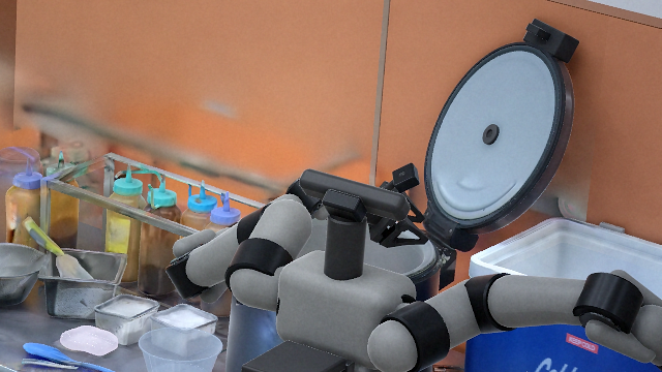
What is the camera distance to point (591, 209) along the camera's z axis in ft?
15.129

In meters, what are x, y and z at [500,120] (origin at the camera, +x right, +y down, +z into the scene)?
(0.313, -0.121, 4.548)

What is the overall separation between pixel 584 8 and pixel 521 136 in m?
0.269

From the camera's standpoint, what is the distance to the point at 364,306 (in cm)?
366.2

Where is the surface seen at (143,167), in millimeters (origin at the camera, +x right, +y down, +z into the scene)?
(-387, -37, 5072)

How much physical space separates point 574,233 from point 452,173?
0.837 ft

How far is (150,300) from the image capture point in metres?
4.844

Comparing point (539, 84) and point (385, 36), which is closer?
point (539, 84)

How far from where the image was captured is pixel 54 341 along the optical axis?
4.790 metres

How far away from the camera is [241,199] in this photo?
4.934 meters

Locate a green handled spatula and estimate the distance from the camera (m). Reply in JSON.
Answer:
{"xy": [63, 267], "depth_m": 4.903}

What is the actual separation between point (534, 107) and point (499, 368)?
0.480 meters

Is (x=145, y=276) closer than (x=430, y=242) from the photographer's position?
No

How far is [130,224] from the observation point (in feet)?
16.518

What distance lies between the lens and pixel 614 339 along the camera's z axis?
3.519m

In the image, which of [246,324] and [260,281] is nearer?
[260,281]

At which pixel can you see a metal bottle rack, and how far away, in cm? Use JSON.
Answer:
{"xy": [89, 196], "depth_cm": 492.0}

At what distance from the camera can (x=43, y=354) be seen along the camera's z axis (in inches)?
184.18

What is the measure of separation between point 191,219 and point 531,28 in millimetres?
865
